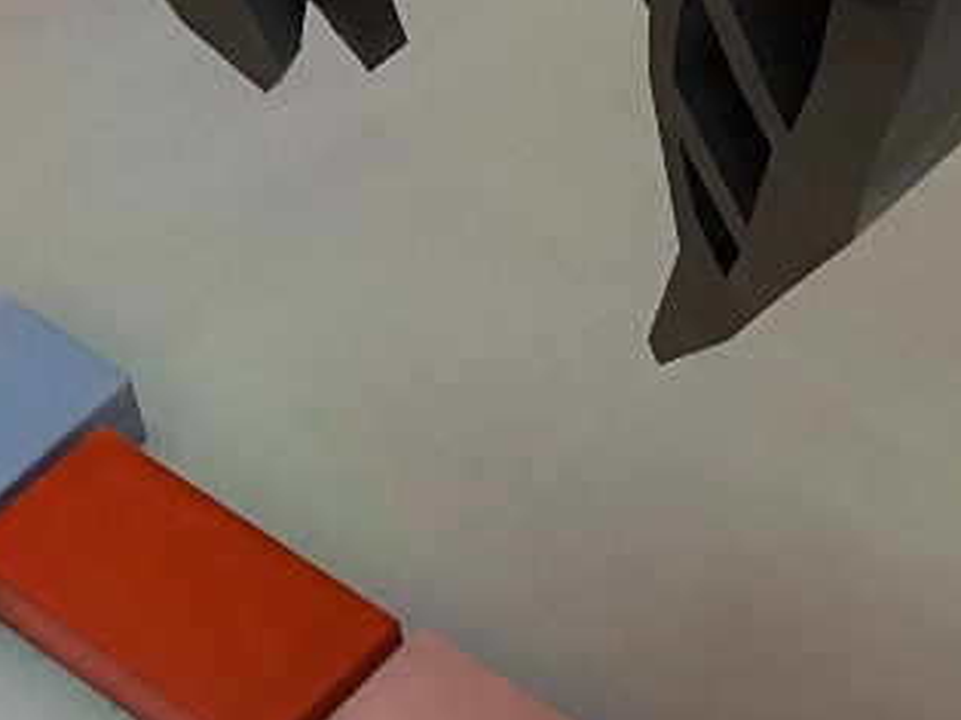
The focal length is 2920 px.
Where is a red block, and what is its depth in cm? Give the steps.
Location: (280, 648)
Opposite edges: (108, 701), (240, 515)
Apparent size = √((240 - 108)² + (701 - 515)²) = 228 px
Real size ≈ 3.1 cm
Distance from the camera = focal length × real size / apparent size = 2920 × 3.1 / 228 = 39.7 cm
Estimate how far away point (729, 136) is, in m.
0.221
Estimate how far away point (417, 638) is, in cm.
38.5
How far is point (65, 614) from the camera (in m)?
0.391
